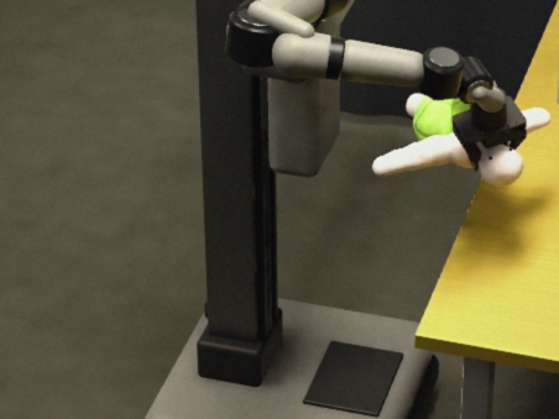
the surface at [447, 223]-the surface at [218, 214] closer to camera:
the surface at [218, 214]
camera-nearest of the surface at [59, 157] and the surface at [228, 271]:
the surface at [228, 271]
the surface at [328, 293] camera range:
4.49 m
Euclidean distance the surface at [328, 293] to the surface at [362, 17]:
0.78 m
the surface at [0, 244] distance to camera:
4.67 m
